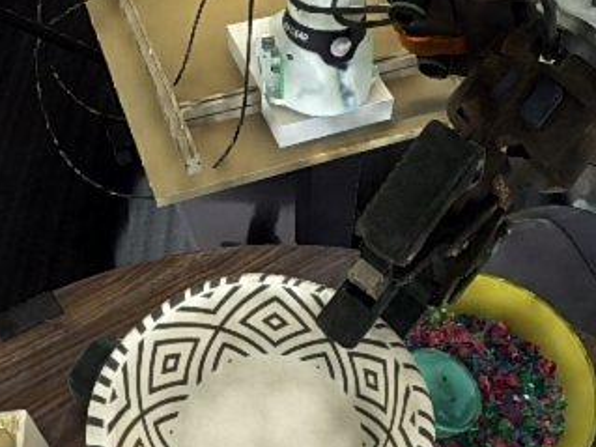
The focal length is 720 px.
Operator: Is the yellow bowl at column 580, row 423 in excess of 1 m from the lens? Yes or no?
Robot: no
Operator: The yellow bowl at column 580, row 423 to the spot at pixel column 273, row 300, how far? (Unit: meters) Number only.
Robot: 0.242
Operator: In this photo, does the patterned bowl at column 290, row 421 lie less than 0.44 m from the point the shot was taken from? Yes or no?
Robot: yes
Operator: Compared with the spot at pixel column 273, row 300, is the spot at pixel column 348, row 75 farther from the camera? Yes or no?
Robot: yes
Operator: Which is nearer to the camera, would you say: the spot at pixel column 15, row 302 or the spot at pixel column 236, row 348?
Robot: spot at pixel column 236, row 348
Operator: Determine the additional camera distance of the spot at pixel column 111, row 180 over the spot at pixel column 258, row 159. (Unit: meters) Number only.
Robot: 0.961
